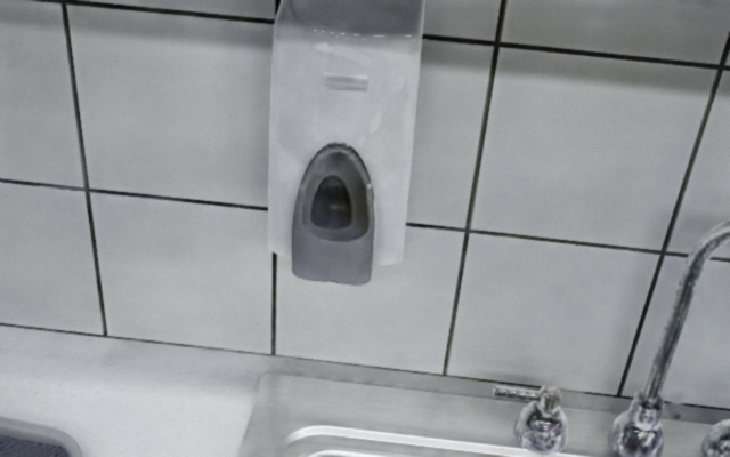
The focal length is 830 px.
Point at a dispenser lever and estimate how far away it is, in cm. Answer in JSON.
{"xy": [327, 254], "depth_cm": 76.5}
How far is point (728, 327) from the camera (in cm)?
90.0
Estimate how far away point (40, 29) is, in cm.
79.3
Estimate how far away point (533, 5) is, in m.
0.738
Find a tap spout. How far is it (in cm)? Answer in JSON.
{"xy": [667, 343], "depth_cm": 81.7}
